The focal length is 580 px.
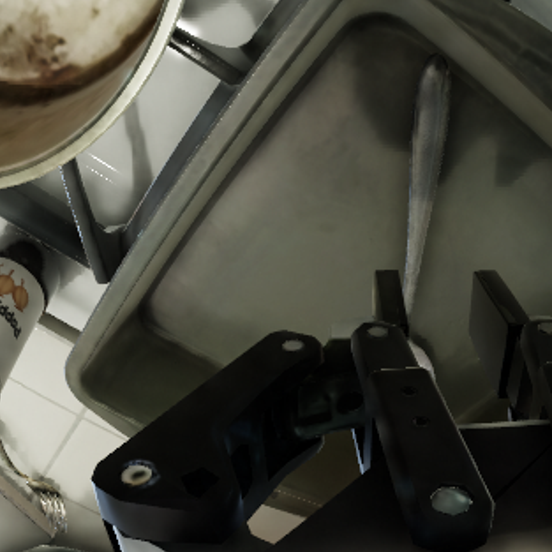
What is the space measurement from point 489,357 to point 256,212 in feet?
0.393

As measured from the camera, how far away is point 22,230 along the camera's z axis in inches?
10.72

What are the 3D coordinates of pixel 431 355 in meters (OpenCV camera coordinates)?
(0.075, 0.039, 0.274)

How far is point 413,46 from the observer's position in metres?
0.190

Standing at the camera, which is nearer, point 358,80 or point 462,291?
point 358,80

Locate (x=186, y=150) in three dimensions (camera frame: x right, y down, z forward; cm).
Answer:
(-4.0, -5.4, 24.7)

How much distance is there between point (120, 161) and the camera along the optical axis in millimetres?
289

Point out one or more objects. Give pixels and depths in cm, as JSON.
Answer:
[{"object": "metal spoon", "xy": [440, 90], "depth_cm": 19.5}]

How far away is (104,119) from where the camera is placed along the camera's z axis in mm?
157

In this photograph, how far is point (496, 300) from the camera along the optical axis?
141 mm

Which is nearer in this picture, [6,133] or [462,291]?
[6,133]

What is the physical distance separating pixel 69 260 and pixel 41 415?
126 mm

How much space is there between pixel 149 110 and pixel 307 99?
0.101 m

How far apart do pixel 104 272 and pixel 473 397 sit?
197 millimetres

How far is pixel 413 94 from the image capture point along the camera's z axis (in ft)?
0.657

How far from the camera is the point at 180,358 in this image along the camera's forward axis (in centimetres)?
27.5

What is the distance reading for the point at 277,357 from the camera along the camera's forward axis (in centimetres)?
11.7
